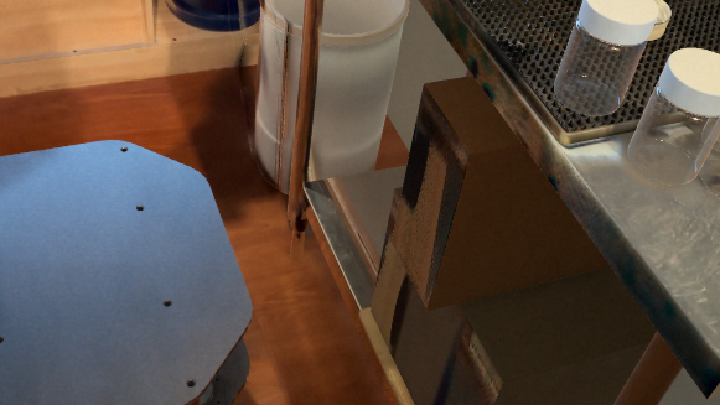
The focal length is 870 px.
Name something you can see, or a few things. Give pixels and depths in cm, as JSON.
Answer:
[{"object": "clear jar", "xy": [679, 156], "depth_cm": 70.7}]

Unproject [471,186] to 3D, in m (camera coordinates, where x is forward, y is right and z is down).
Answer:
(0.974, 0.124, -0.018)

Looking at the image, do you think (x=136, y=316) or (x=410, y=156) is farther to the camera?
(x=136, y=316)

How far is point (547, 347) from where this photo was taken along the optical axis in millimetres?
1114

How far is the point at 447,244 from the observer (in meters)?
1.038

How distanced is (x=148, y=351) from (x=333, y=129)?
754 millimetres

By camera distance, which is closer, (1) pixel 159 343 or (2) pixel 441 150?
(2) pixel 441 150

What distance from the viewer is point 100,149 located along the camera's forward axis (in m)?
1.455

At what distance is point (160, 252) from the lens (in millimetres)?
1317

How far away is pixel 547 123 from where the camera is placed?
76.9 centimetres

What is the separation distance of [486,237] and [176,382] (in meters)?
0.457

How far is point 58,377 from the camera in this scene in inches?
45.26

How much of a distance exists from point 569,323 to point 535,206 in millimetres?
193

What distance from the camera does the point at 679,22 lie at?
0.902 metres

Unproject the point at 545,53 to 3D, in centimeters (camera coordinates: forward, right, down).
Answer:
(82.9, 17.6, -14.1)

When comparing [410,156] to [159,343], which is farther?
[159,343]

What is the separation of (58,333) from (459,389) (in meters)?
0.555

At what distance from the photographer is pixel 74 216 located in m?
1.347
